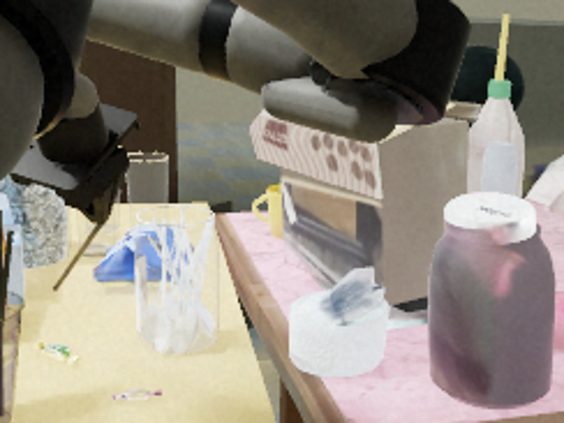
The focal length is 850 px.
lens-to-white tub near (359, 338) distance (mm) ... 932
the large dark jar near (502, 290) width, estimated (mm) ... 132
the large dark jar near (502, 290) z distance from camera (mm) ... 846
